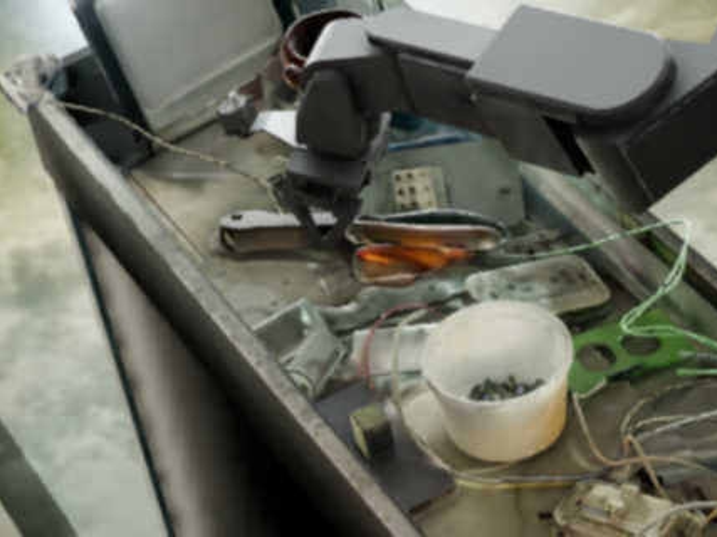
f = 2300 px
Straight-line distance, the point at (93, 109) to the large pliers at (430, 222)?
0.4 m

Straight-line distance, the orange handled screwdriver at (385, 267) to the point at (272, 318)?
0.1 m

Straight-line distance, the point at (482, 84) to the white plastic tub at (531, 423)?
0.3 m

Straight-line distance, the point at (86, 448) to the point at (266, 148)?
1.1 m

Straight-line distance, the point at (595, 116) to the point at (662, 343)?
0.3 m

